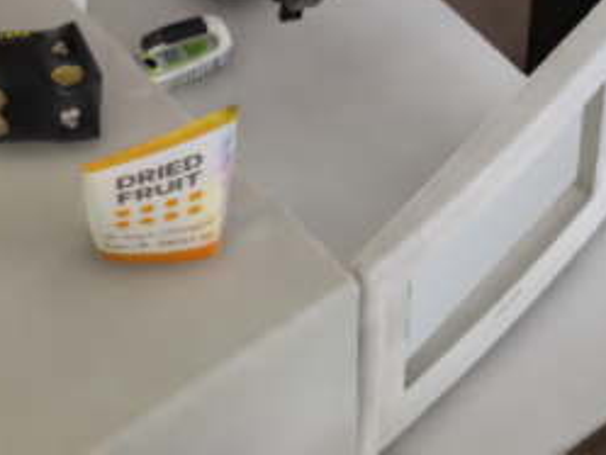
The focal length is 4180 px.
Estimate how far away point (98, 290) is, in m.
3.596
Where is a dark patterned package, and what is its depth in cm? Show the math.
Position in the image: (35, 108)
Edges: (6, 31), (6, 142)
Size in the image = 142 - 31 = 111 px
Physical size ~ 9.8 cm
Depth = focal length * physical size / size in the image = 4180 * 9.8 / 111 = 369.0 cm
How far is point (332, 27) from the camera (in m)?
4.168
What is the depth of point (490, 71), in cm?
412.5
